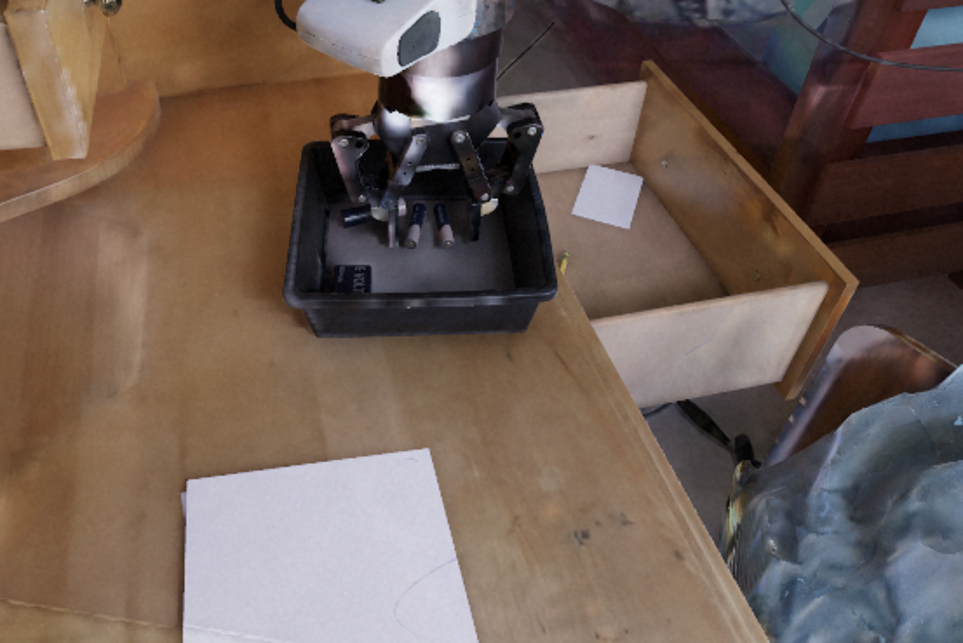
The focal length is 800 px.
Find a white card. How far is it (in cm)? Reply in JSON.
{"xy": [612, 204], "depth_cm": 87.6}
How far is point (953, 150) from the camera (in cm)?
137.0
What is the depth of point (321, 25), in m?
0.41
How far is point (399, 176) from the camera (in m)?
0.53
